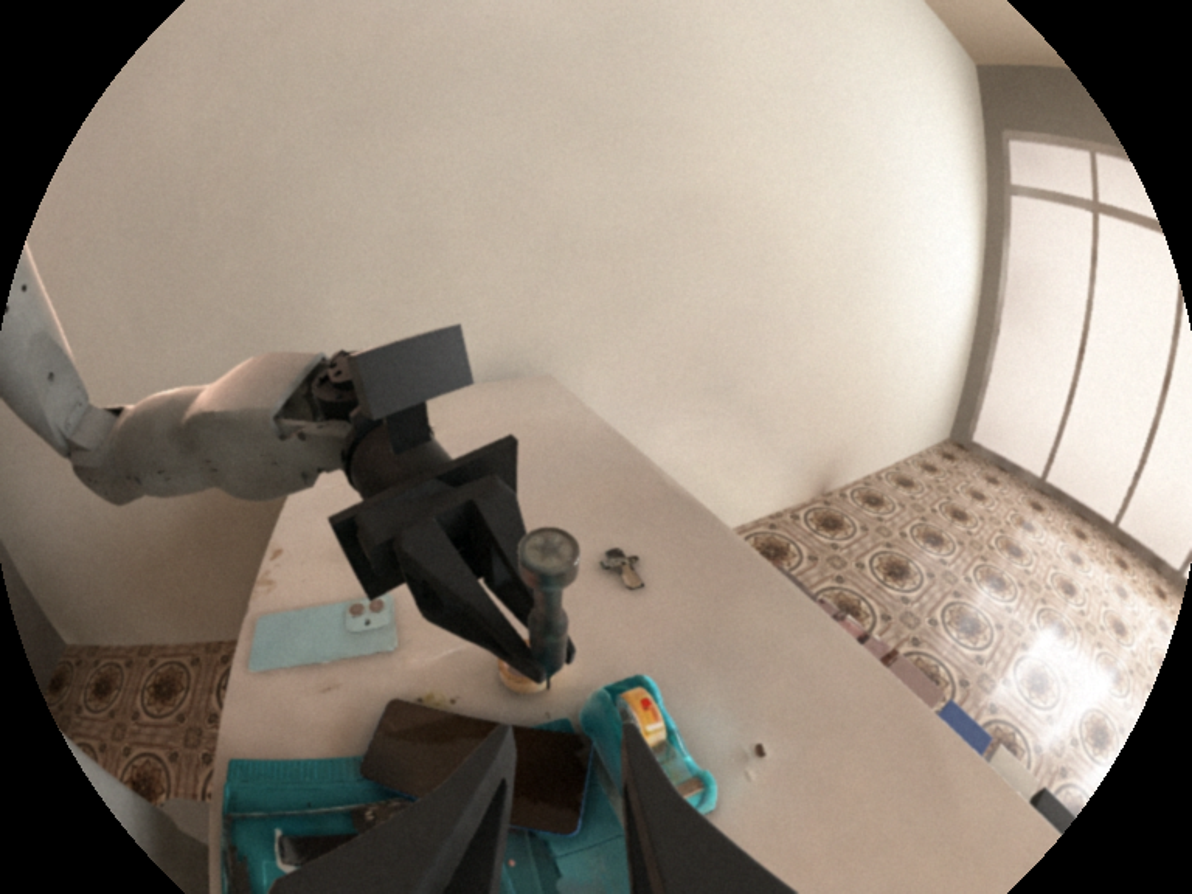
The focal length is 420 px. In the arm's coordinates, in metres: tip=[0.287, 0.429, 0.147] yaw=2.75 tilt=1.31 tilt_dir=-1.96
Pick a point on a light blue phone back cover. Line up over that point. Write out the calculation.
Light blue phone back cover: at (273, 641)
Going straight down, the gripper lands at: (582, 846)
Gap right in the picture ≈ -0.313 m
Gap up in the picture ≈ 0.135 m
Picture right, in the arm's axes = (cos(yaw), sin(yaw)) = (cos(2.75), sin(2.75)) = (-0.924, 0.382)
Picture up, in the arm's axes = (-sin(yaw), cos(yaw)) = (-0.382, -0.924)
Move = gap right × picture right + gap up × picture up = -0.313 × (-0.924, 0.382) + 0.135 × (-0.382, -0.924) = (0.238, -0.244) m
Goal = tip + move = (0.287, 0.429) + (0.238, -0.244) = (0.525, 0.185) m
Distance to move = √(0.238² + (-0.244)²) = 0.341 m
Already lined up (within 0.02 m)? 0.341 ≥ 0.02, so no
